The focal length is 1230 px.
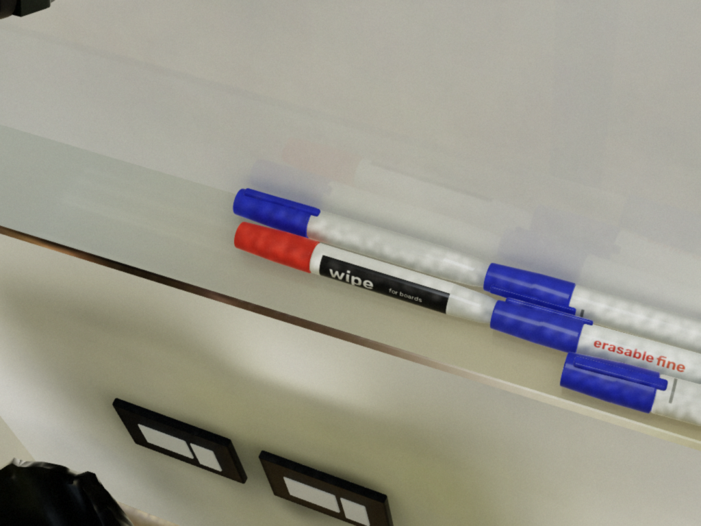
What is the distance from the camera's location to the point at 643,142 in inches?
19.58

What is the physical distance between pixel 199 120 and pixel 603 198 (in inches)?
8.29

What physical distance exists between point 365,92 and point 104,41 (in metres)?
0.142

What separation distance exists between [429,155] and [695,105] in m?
0.137

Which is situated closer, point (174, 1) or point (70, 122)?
point (174, 1)

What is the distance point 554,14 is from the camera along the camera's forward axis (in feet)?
1.506

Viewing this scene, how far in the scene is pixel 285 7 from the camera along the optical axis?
0.521 meters

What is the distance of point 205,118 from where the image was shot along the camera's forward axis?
0.619m

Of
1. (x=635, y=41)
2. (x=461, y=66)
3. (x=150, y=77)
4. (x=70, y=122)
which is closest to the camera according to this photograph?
(x=635, y=41)

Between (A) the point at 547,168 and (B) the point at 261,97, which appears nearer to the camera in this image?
(A) the point at 547,168

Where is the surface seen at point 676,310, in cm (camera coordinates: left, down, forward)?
(-15.6, 2.3, 58.7)

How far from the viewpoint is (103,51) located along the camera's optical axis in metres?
0.607

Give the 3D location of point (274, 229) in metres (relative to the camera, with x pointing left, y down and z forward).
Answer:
(0.039, -0.017, 0.632)

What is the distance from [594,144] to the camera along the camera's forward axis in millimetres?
511

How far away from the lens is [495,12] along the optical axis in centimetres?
47.1

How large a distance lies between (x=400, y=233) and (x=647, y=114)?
0.577 feet

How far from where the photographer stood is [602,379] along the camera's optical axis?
562 millimetres

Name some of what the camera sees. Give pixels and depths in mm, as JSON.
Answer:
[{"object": "blue marker", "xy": [422, 259], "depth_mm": 616}]
